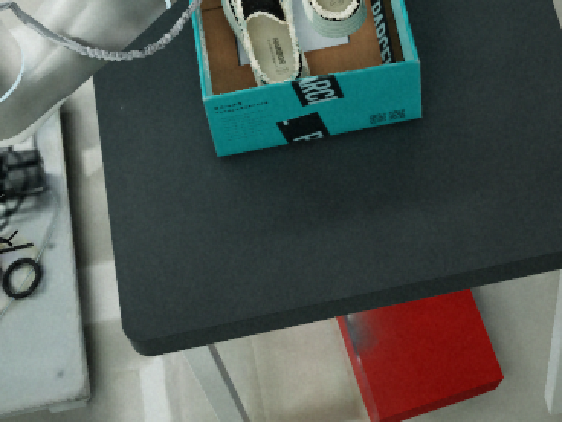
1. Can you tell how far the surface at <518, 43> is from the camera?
About 1.92 m from the camera.
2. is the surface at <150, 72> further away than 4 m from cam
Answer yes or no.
no
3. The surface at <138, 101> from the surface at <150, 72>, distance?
About 0.05 m, straight-line.
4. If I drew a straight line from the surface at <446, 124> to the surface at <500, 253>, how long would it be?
Close to 0.21 m.
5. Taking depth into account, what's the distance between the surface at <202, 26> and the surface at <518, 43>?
Somewhere around 0.47 m.
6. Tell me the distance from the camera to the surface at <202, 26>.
Depth: 1.98 m.
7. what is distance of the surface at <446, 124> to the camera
It's roughly 1.87 m from the lens.
